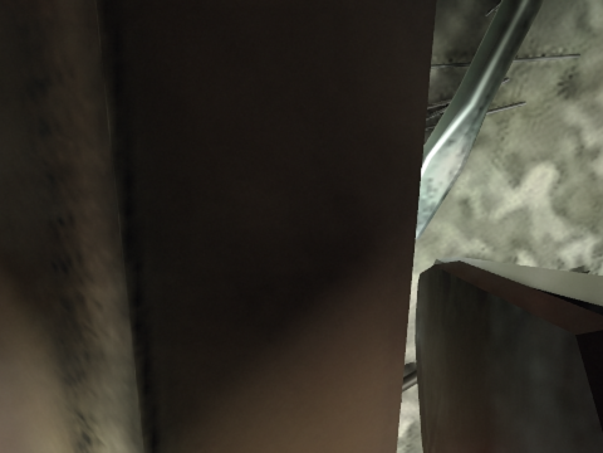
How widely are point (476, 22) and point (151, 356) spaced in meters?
0.08

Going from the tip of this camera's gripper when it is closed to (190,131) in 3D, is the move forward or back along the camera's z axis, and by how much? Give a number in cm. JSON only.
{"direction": "back", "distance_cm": 2.7}

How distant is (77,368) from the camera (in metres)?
0.08

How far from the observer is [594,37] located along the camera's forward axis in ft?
0.43

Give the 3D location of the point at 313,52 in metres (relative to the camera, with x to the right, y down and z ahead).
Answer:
(0.001, -0.014, 0.069)

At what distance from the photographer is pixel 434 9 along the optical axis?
3.04 inches

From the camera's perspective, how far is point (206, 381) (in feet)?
0.24

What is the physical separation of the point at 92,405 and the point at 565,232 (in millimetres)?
98

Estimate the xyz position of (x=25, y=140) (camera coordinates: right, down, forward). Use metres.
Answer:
(-0.022, -0.007, 0.068)

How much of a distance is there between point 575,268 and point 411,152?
0.08 m

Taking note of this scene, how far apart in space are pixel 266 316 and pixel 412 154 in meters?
0.02

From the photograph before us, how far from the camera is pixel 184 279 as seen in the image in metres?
0.07

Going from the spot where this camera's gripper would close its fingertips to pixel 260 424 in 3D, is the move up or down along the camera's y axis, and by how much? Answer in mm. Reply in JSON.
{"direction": "down", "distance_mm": 17}

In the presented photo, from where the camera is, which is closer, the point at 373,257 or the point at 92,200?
the point at 92,200

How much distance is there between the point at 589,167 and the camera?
0.14 meters

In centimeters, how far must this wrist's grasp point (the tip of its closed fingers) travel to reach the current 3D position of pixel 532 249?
8.0

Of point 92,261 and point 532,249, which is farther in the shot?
point 532,249

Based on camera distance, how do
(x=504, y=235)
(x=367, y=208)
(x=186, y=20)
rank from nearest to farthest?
(x=186, y=20)
(x=367, y=208)
(x=504, y=235)

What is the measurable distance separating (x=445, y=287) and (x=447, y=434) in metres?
0.01

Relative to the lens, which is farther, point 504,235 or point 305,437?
point 504,235

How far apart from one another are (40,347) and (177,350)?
0.70 inches

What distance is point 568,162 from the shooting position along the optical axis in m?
0.14

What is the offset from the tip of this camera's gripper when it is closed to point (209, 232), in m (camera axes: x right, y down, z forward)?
(0.006, -0.002, -0.022)

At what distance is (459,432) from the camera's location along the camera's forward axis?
2.53 inches

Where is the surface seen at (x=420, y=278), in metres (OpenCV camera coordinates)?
(0.013, 0.006, 0.089)

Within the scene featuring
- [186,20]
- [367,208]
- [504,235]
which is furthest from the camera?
[504,235]

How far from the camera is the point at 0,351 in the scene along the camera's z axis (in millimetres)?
89
